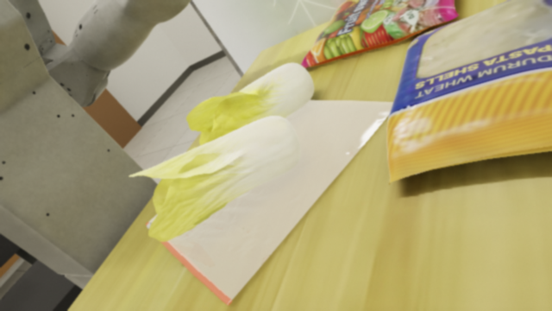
range the spot at <122, 161> to the yellow white cabbage at pixel <175, 204>: 30 centimeters
camera-to-yellow white cabbage at pixel <175, 204> distance: 38 centimeters
depth at the spot at <404, 199>: 32 centimeters
the spot at <122, 161> z distance from camera: 63 centimeters
the spot at <21, 97> depth: 53 centimeters
